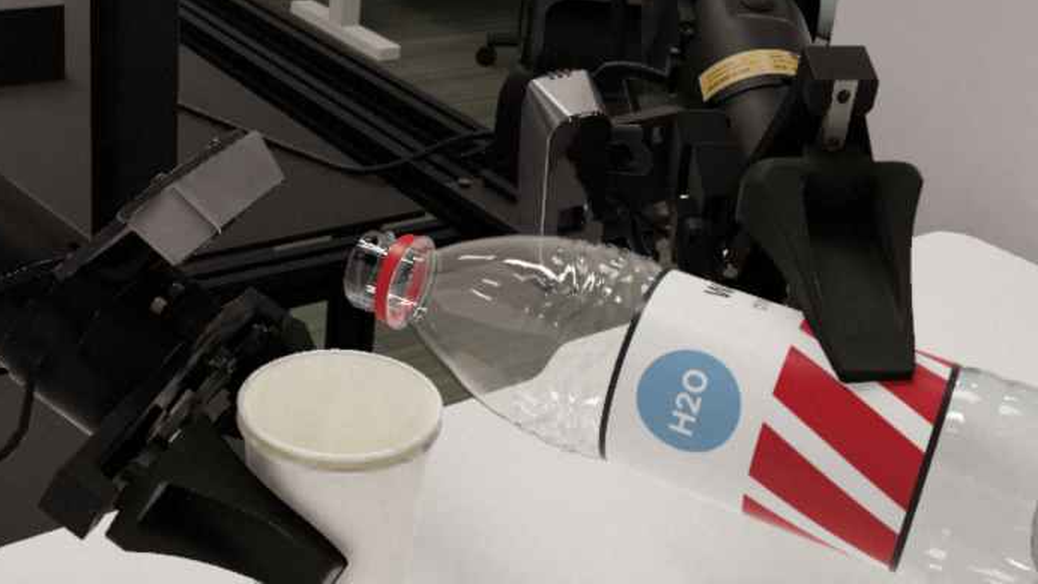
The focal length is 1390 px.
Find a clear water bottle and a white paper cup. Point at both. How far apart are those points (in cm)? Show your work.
Clear water bottle: at (891, 484), depth: about 37.5 cm
White paper cup: at (328, 458), depth: about 45.8 cm
Gap in the image plane: about 16.0 cm
Depth gap = 45.8 - 37.5 = 8.3 cm
Straight-line distance = sqrt(gap in the image plane^2 + depth gap^2) = sqrt(16.0^2 + 8.3^2) = 18.0 cm
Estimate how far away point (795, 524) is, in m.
0.396
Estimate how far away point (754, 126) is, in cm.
48.3
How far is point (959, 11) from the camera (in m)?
1.089
